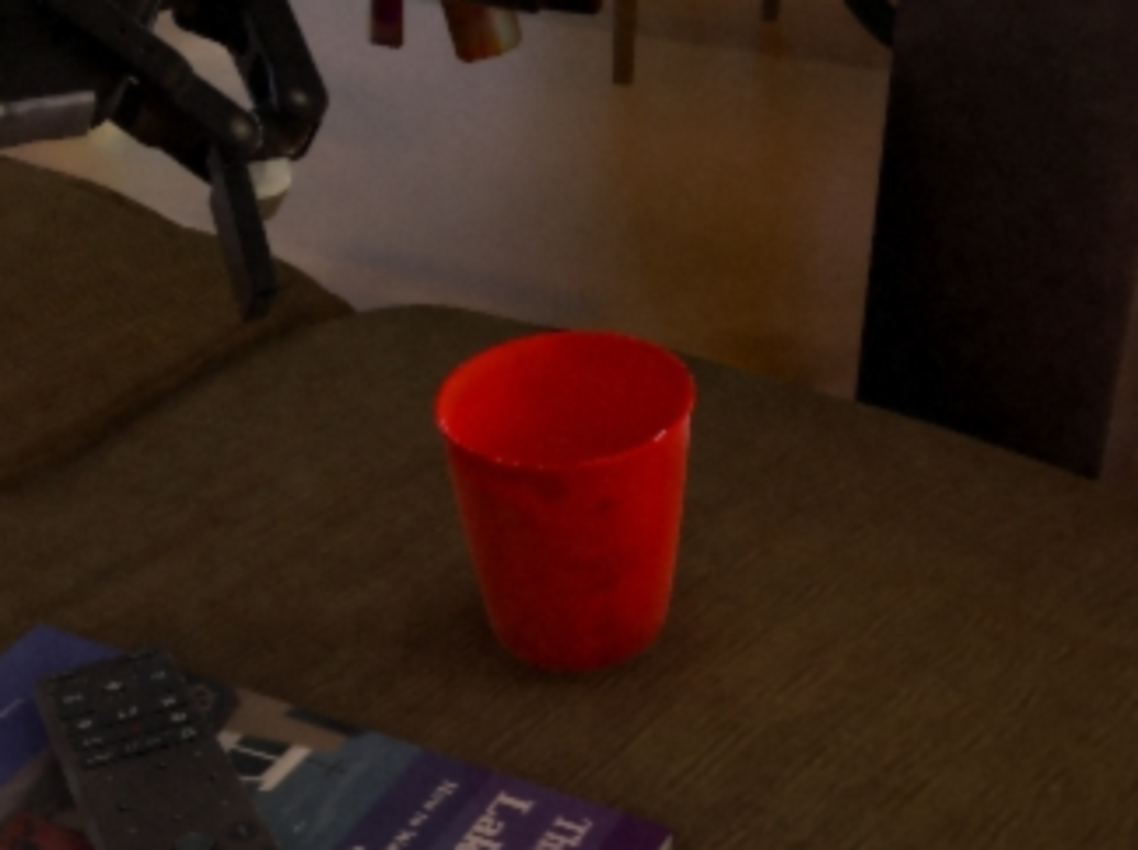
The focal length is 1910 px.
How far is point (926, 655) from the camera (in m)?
0.579
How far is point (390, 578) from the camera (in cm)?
65.0
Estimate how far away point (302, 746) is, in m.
0.566
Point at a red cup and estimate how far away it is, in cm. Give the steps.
Location: (558, 508)
Edge pixels: (563, 332), (563, 671)
Apparent span = 671 − 332 = 339 px
Physical span ≈ 10.5 cm
Distance = focal length × physical span ÷ apparent span = 1910 × 10.5 ÷ 339 = 59.2 cm
